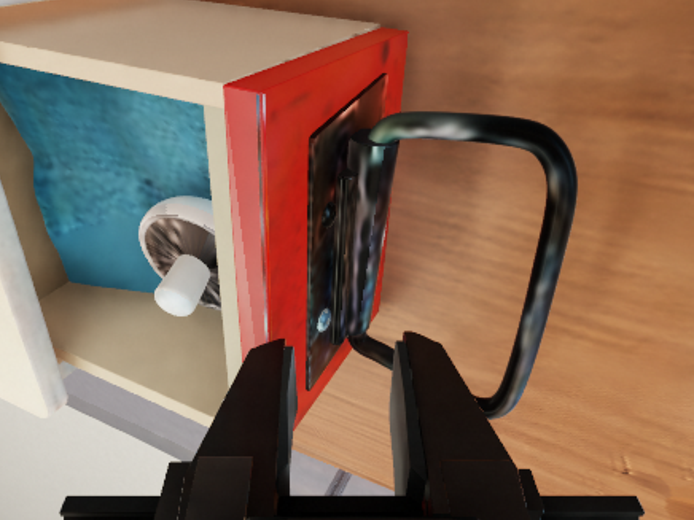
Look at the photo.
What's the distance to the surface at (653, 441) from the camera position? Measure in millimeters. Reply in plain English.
The surface at (653, 441) has a depth from the camera of 213 millimeters.
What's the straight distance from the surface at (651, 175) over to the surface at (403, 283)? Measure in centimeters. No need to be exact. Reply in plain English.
The distance of the surface at (651, 175) from the surface at (403, 283) is about 10 centimeters.
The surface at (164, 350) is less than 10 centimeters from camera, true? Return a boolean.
false
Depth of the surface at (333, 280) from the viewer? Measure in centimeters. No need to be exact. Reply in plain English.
The depth of the surface at (333, 280) is 17 centimeters.
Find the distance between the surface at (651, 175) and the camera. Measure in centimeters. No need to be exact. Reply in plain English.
The camera is separated from the surface at (651, 175) by 17 centimeters.
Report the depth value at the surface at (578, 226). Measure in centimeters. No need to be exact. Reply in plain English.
The distance from the camera to the surface at (578, 226) is 19 centimeters.
